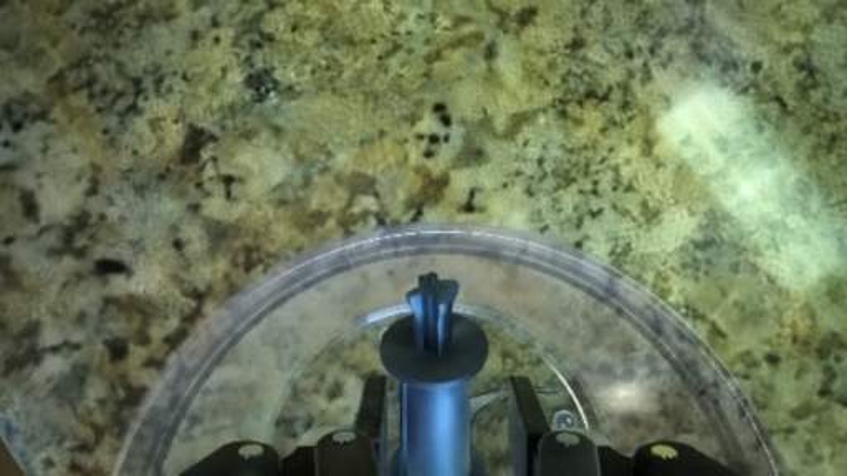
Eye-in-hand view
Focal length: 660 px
Question: Work out where to send the fingers, relative to themselves, to reach the surface at (397,86). Answer in metres. Answer in a sentence.
Answer: To land the fingertips on the surface at (397,86), translate the gripper 0.017 metres left, 0.094 metres up and 0.083 metres forward.

Question: Lateral offset direction of the surface at (93,37) relative to the TCP: left or right? Answer in a sentence.
Answer: From the hand's current position, the surface at (93,37) is to the left.

Question: How do I get my jaws over to the surface at (296,95)? Need all three directions. Answer in metres. Answer in a sentence.
Answer: For the tool tip to get to the surface at (296,95), move it 0.055 metres left, 0.090 metres up and 0.082 metres forward.

Question: What forward distance along the tool axis separates the fingertips from the surface at (93,37), in metres? Answer in a sentence.
Answer: Looking down the gripper's axis, the fingertips are behind the surface at (93,37) by 0.090 metres.

